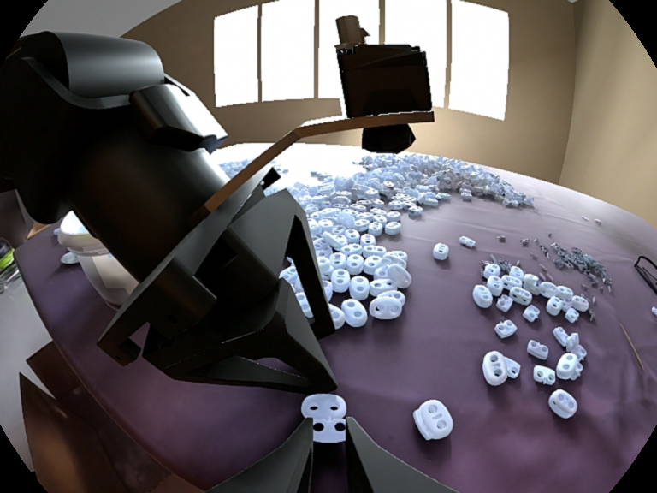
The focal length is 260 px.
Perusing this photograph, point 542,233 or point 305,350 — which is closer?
point 305,350

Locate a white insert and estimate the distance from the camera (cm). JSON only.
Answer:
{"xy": [334, 436], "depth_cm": 9.7}

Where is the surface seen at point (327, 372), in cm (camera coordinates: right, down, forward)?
(-0.1, 5.5, 10.3)

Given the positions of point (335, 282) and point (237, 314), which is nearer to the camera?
point (237, 314)

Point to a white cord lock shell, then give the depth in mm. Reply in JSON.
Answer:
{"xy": [564, 409], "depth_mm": 84}

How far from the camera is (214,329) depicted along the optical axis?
0.069 metres

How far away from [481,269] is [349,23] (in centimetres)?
23.0

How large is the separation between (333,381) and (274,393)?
3.8 cm

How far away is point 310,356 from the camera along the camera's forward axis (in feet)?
0.275

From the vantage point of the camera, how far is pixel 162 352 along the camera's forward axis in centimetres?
7.2

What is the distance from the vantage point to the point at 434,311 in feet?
0.581

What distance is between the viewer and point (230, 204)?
7.5cm

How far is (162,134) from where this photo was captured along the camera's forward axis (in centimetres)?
6.2

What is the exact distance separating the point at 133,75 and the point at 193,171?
0.053 meters

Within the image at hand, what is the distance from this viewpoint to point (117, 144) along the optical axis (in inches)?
2.16

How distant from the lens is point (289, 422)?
0.108 metres

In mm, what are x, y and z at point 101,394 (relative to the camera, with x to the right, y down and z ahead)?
(-144, 94, 98)

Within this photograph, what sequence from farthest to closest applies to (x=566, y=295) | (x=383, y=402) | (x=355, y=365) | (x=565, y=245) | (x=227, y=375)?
(x=565, y=245) → (x=566, y=295) → (x=355, y=365) → (x=383, y=402) → (x=227, y=375)

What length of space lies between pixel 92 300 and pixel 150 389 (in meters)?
0.132
